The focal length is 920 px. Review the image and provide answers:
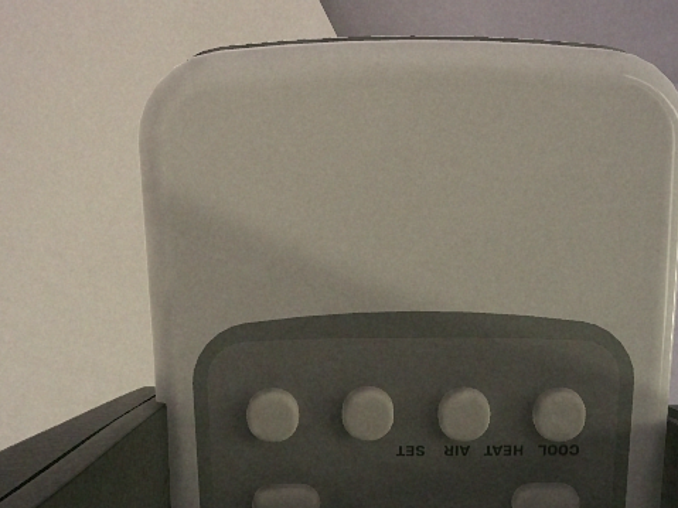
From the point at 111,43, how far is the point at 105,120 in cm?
3.2

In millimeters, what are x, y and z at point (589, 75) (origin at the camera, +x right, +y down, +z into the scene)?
(23, -17, 85)

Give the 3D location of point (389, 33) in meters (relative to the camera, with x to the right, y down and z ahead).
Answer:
(0.041, -0.179, 0.748)

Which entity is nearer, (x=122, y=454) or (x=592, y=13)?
(x=122, y=454)

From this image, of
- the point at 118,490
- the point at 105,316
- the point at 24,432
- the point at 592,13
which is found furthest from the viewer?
the point at 592,13

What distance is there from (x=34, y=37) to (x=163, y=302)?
0.857 ft

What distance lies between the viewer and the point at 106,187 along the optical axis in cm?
37.1

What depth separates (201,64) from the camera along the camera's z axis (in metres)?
0.087

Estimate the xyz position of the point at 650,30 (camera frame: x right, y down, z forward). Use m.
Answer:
(0.244, -0.175, 0.713)

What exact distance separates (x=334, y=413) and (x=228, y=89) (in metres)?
0.034

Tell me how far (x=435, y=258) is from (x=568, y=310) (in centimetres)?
1.4

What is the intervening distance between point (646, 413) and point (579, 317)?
0.042 ft

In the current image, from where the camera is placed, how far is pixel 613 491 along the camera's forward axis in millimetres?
95

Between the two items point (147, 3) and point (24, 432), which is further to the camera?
point (147, 3)

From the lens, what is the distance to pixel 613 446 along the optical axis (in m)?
0.094

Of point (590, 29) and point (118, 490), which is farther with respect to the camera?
point (590, 29)

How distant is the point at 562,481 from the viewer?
95mm

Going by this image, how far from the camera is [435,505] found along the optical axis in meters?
0.096

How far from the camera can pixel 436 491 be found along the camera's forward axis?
9.6cm

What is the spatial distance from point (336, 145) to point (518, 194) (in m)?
0.018

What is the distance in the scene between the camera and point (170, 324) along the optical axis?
93mm

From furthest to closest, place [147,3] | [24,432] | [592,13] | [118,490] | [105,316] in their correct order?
[592,13] → [147,3] → [105,316] → [24,432] → [118,490]

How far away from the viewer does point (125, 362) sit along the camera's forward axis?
1.263 feet
